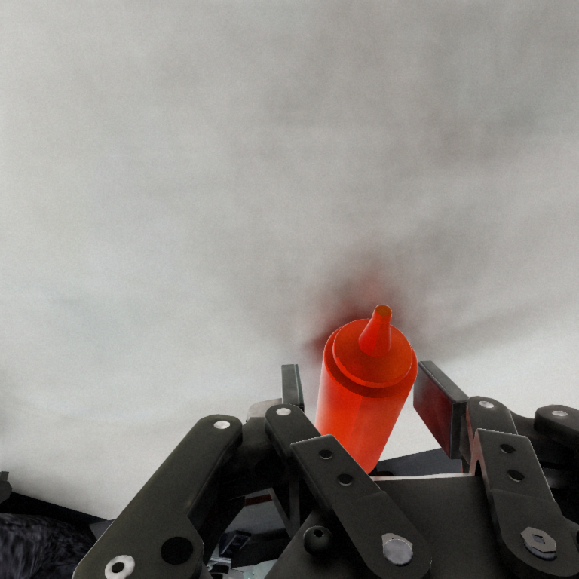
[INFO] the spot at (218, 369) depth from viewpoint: 18.3 cm
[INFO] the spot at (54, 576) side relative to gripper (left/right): left
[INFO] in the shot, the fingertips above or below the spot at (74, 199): below
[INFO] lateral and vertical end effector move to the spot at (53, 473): left by 18.7 cm and down by 10.7 cm
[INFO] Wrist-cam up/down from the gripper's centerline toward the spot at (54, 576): down
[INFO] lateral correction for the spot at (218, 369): left by 6.2 cm
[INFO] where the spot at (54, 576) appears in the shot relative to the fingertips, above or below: below
